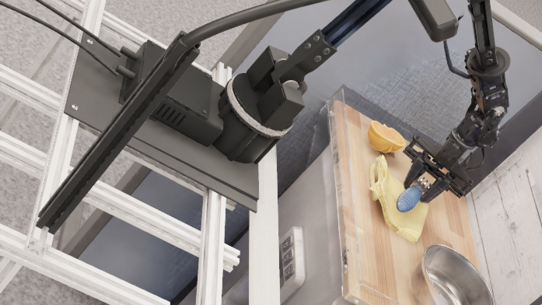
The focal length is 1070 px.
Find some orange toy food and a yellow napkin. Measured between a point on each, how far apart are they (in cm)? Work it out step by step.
Orange toy food: pixel (386, 137), depth ~ 153.1 cm
Yellow napkin: pixel (395, 220), depth ~ 144.3 cm
Offset across the image ~ 11.5 cm
Depth offset = 153.1 - 144.3 = 8.8 cm
Straight-line distance = sqrt(offset across the image**2 + depth offset**2) = sqrt(11.5**2 + 8.8**2) = 14.5 cm
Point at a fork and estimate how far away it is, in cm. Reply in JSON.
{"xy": [404, 198], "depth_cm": 143.2}
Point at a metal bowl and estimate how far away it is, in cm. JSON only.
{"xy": [449, 278], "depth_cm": 142.5}
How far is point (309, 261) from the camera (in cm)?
145.5
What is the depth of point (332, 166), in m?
1.531
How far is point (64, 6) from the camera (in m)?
1.360
